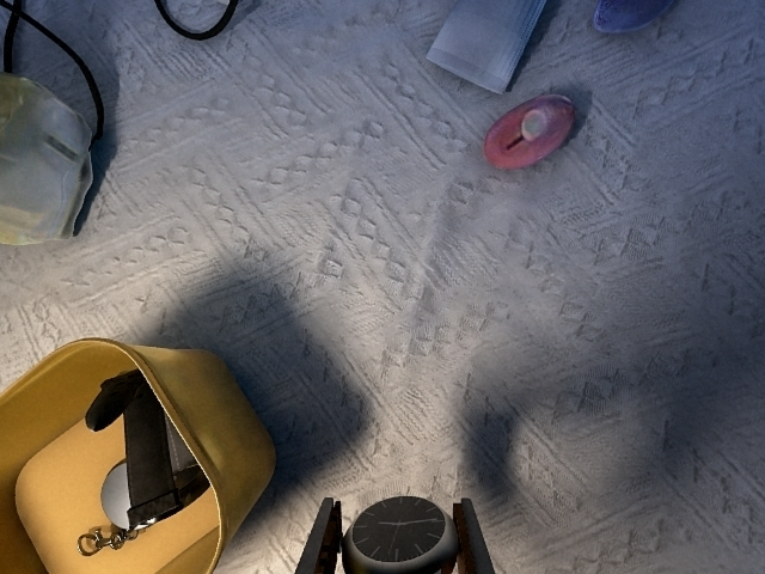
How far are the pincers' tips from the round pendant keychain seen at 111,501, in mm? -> roughly 164 mm
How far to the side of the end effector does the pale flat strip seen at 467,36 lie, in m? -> right by 0.040 m
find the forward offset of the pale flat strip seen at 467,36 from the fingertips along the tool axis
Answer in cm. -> roughly 9.4 cm
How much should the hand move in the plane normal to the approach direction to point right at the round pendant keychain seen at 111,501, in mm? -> left by 156 mm and down by 34 mm
